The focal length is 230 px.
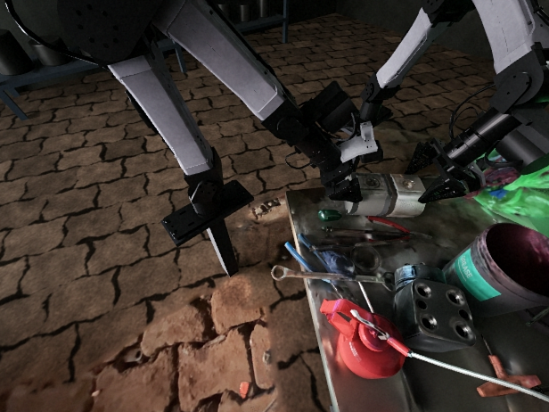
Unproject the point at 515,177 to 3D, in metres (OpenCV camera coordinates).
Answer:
(0.564, -0.068, 0.535)

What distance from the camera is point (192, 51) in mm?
287

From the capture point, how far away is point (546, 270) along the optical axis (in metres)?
0.38

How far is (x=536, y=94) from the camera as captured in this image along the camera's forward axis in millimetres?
332

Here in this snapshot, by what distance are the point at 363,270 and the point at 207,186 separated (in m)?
0.36

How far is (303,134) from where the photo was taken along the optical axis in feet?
1.31

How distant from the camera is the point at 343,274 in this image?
46.3 centimetres

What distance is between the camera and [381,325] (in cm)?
34.5

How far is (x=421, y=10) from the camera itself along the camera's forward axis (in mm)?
490

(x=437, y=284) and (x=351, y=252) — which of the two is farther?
(x=351, y=252)

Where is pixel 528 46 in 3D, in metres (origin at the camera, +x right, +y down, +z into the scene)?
(0.369, -0.230, 0.331)

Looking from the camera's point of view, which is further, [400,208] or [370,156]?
[400,208]

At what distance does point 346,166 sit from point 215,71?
0.28 metres

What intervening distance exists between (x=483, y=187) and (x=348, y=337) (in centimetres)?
53.1

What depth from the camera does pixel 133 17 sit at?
9.38 inches

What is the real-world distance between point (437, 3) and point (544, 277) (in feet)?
1.74

